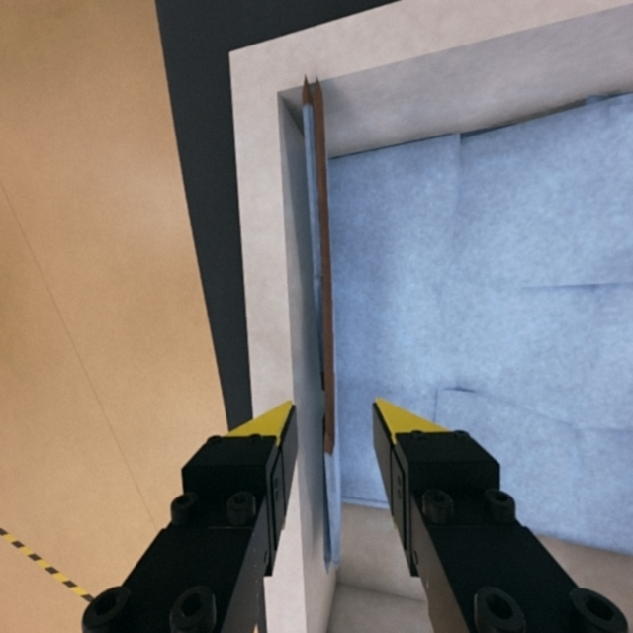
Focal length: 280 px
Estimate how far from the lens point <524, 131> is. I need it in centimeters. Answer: About 14.6 cm from the camera.
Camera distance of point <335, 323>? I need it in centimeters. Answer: 18.9 cm, roughly.
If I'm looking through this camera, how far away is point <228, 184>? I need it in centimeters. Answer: I'd say 21.5 cm.
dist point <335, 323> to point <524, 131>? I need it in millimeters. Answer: About 145 mm, straight-line.
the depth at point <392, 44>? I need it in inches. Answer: Point <392, 44> sits about 4.4 in away.
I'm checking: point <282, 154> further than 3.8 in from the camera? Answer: yes
